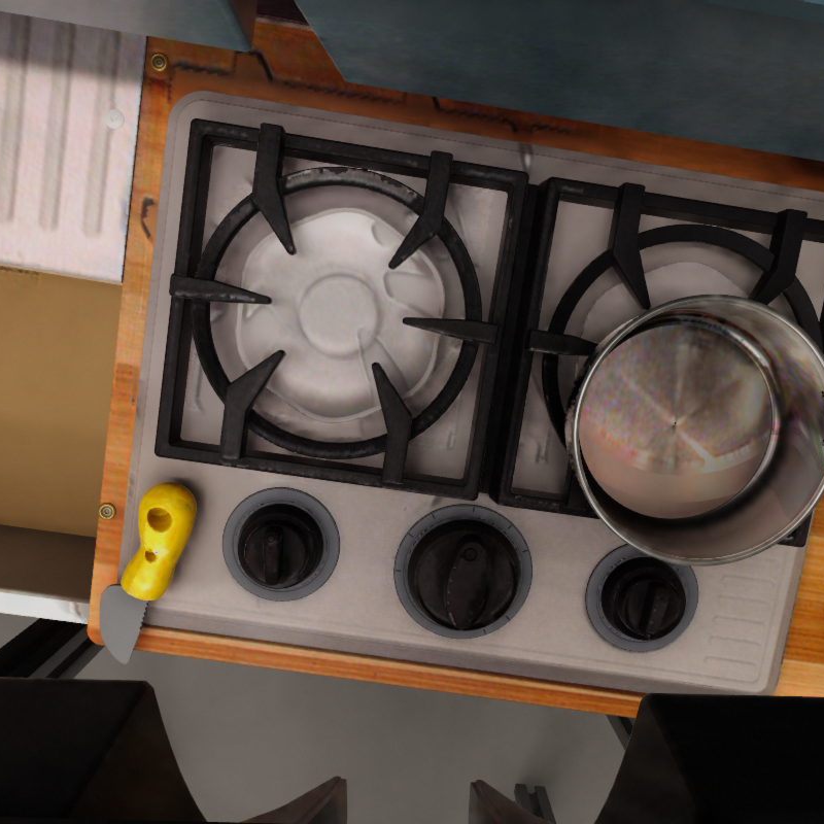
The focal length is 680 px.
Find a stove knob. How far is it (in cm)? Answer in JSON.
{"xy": [475, 575], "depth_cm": 28.5}
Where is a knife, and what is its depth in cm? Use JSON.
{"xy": [119, 613], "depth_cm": 29.4}
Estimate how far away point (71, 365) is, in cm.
39.0
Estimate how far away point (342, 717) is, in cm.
87.4
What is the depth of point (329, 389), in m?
0.289
